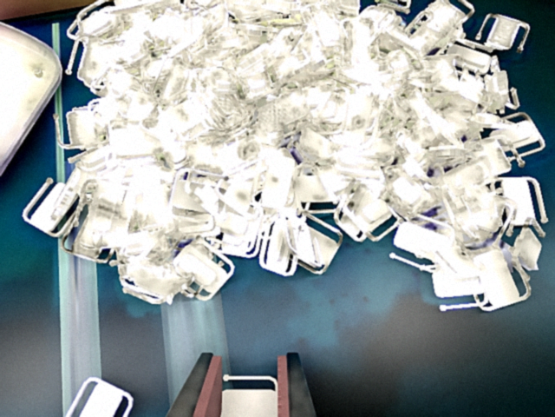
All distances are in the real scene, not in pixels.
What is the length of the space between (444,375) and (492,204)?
0.066 meters

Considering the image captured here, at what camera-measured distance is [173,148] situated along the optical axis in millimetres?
181

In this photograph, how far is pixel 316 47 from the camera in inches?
7.75

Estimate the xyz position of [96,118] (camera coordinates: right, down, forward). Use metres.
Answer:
(-0.078, -0.039, 0.194)

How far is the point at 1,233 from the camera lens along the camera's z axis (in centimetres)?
18.2

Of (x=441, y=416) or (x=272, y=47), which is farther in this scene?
(x=272, y=47)

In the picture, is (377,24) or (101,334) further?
(377,24)

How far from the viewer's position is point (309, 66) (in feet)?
0.576

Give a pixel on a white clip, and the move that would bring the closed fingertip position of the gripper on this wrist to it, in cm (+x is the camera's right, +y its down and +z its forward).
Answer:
[99,398], offset (-5.3, 0.6, 0.4)

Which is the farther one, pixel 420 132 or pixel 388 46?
pixel 388 46

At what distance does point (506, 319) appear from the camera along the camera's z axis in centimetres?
17.0

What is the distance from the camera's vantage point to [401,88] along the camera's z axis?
186 mm

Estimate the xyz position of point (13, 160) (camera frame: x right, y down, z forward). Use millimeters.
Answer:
(-114, -21, 193)

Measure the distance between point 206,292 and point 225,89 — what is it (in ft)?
0.260

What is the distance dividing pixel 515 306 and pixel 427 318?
0.113 ft

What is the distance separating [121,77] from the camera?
190mm

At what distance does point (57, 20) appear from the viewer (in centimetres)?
21.8

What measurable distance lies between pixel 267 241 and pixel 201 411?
0.246 feet
